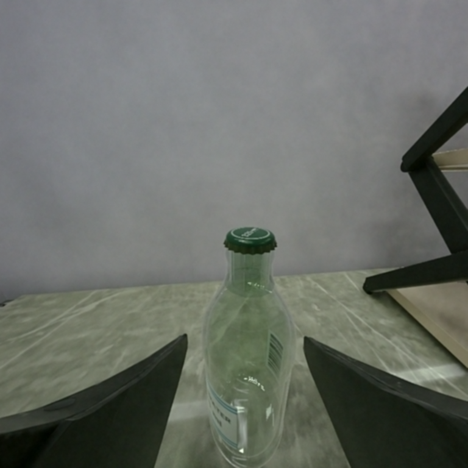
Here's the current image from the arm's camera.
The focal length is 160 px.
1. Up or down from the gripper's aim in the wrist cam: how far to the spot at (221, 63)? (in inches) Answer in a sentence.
Looking through the wrist camera, the vertical separation between the gripper's forward line and the spot at (221, 63) is 9.5 in up.
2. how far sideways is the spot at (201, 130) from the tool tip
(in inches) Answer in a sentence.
Compared with the fingertips, the spot at (201, 130) sits off to the side by 2.2 in to the left.
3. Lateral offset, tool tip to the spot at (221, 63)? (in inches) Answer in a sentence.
Measured left/right from the fingertips, the spot at (221, 63) sits 1.0 in to the left.
